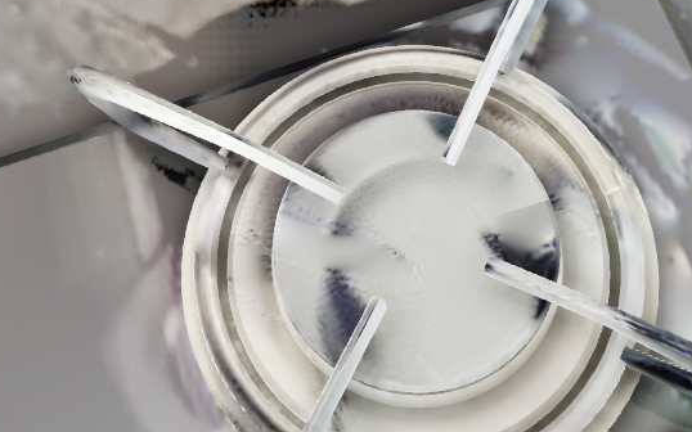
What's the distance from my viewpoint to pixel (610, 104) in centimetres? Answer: 23.3
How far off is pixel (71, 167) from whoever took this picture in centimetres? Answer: 24.3
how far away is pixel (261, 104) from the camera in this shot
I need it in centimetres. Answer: 24.0
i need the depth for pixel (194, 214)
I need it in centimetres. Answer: 23.2
